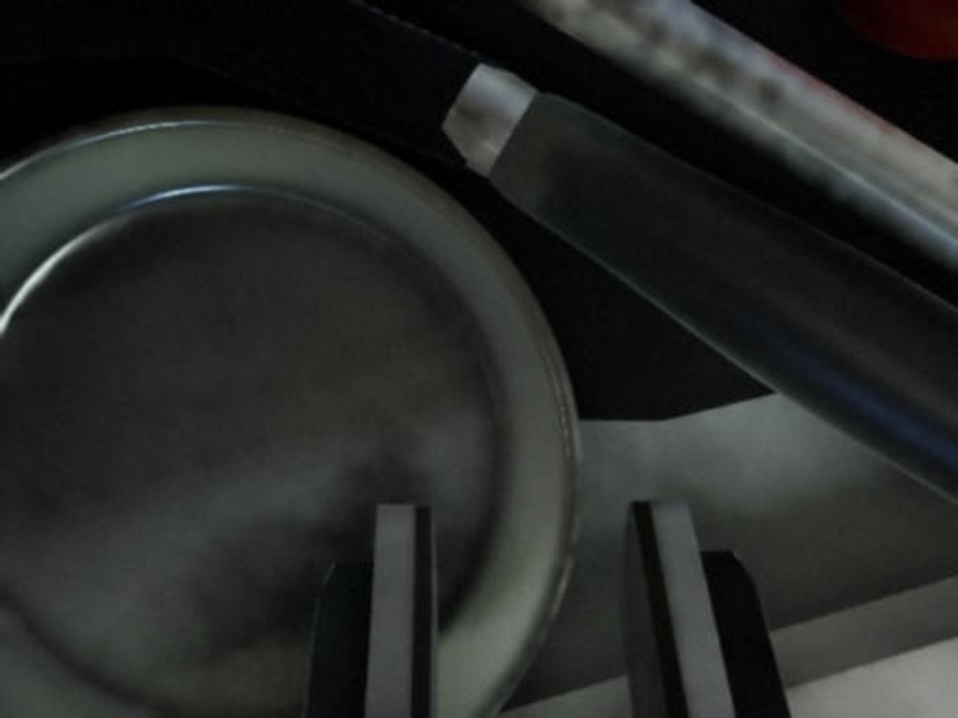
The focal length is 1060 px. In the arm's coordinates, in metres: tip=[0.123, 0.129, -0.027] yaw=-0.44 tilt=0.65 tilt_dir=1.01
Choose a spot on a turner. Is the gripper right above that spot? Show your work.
Turner: at (652, 45)
Spot straight below the gripper: (514, 508)
Gap right in the picture ≈ 0.014 m
Gap up in the picture ≈ 0.061 m
Picture right, in the arm's axes = (cos(yaw), sin(yaw)) = (cos(-0.44), sin(-0.44)) = (0.905, -0.426)
Picture up, in the arm's axes = (-sin(yaw), cos(yaw)) = (0.426, 0.905)
Move = gap right * picture right + gap up * picture up = 0.014 * (0.905, -0.426) + 0.061 * (0.426, 0.905) = (0.039, 0.049) m
Goal = tip + move = (0.123, 0.129) + (0.039, 0.049) = (0.162, 0.178) m
Distance to move = sqrt(0.039^2 + 0.049^2) = 0.063 m
Lined up (within 0.02 m)? 0.063 >= 0.02, so no
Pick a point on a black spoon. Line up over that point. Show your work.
Black spoon: at (764, 275)
Spot straight below the gripper: (514, 508)
Gap right in the picture ≈ 0.028 m
Gap up in the picture ≈ 0.033 m
Picture right, in the arm's axes = (cos(yaw), sin(yaw)) = (cos(-0.44), sin(-0.44)) = (0.905, -0.426)
Picture up, in the arm's axes = (-sin(yaw), cos(yaw)) = (0.426, 0.905)
Move = gap right * picture right + gap up * picture up = 0.028 * (0.905, -0.426) + 0.033 * (0.426, 0.905) = (0.039, 0.018) m
Goal = tip + move = (0.123, 0.129) + (0.039, 0.018) = (0.162, 0.147) m
Distance to move = sqrt(0.039^2 + 0.018^2) = 0.043 m
Lined up before the move (within 0.02 m)? 0.043 >= 0.02, so no
